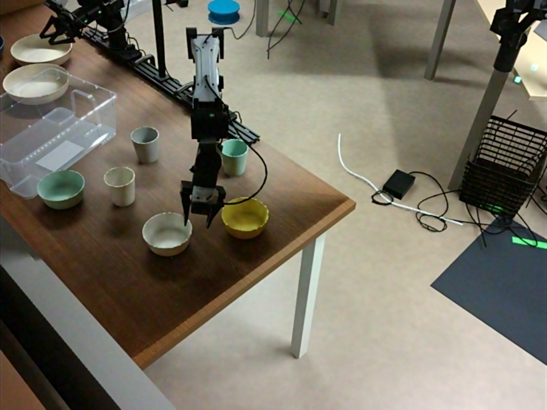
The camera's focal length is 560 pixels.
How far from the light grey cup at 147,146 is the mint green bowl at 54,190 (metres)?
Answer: 0.28m.
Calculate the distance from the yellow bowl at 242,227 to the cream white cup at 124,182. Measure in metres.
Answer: 0.34m.
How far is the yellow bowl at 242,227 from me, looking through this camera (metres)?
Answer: 1.43m.
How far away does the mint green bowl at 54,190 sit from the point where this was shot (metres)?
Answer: 1.50m.
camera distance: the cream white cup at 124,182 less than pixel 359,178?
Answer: Yes.
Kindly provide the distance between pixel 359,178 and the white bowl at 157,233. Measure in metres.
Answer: 1.51m.
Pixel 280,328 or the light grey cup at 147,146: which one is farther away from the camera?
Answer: Pixel 280,328.
